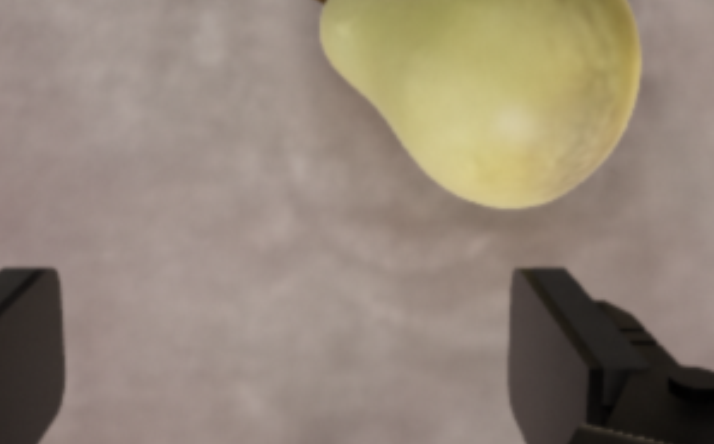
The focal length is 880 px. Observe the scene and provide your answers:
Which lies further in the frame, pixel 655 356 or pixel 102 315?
pixel 102 315

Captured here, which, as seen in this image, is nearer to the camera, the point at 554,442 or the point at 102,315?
the point at 554,442

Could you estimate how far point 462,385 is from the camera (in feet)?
0.81

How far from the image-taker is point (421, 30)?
21.3 centimetres

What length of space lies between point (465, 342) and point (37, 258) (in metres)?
0.12

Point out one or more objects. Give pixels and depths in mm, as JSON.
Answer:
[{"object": "yellow pear", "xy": [513, 63], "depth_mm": 199}]

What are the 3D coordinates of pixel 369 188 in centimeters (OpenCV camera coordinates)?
(0.3, -1.0, 25.8)

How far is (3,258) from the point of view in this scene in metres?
0.25

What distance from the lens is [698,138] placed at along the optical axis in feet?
0.85

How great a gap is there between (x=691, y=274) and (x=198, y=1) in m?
0.17

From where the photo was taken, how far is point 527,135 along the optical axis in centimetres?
20.6

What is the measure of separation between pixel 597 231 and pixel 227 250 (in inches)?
4.17

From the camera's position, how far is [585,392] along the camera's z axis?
0.10 m

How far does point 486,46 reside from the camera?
20.1cm

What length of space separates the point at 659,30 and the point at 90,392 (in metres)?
0.20

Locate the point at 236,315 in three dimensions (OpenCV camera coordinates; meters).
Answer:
(-0.034, 0.026, 0.251)

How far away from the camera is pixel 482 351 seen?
249 mm
